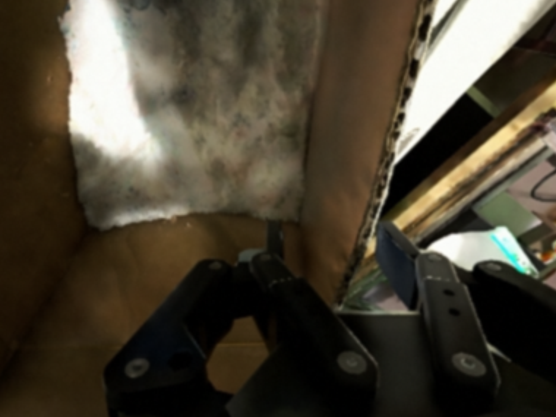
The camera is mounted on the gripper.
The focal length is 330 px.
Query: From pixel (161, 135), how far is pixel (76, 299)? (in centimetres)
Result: roughly 13.2 centimetres
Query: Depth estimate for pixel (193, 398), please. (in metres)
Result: roughly 0.075 metres
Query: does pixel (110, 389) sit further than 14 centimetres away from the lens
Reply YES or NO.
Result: NO
